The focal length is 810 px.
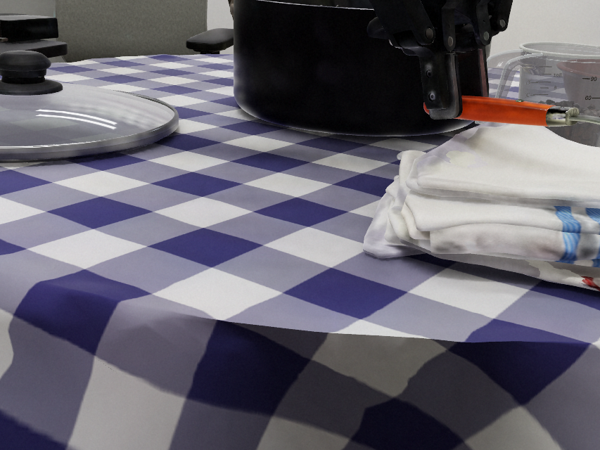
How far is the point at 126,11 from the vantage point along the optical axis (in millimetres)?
2186

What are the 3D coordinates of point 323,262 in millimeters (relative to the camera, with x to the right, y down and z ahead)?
(12, 19, 412)

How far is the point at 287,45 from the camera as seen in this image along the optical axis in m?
0.673

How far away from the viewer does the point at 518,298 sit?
379 mm

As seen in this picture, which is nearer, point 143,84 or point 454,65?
point 454,65

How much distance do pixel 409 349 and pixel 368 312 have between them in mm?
30

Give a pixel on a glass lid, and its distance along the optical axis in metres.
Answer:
(35, 126), 0.584 metres

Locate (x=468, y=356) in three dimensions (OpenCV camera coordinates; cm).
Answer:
(7.1, 5.5, 33.6)

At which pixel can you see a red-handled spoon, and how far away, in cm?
[551, 114], 43.8 cm

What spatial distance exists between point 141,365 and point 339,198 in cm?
21.1

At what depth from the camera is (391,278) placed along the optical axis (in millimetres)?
396

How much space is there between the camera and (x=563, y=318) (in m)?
0.360

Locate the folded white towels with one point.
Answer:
(576, 180)

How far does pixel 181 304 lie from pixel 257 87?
15.25 inches

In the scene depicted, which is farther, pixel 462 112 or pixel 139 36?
pixel 139 36

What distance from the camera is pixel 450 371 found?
0.344m

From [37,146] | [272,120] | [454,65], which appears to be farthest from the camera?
[272,120]

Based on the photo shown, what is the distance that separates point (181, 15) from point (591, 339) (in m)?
1.932

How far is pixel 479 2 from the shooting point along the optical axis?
47.6 cm

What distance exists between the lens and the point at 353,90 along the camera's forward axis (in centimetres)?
66.5
